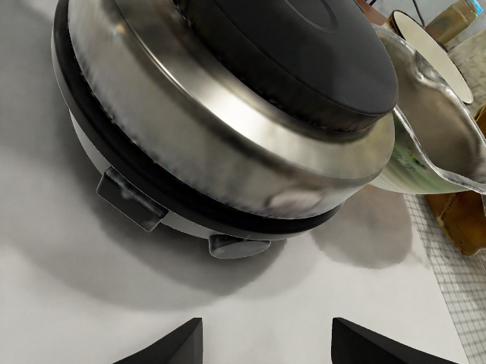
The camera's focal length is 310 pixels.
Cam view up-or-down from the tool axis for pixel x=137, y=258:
Up.
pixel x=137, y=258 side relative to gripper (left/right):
Left.
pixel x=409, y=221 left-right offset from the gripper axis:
11.8cm to the right.
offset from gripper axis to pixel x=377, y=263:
7.4cm to the right; 1.4cm down.
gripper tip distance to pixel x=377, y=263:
11.7cm.
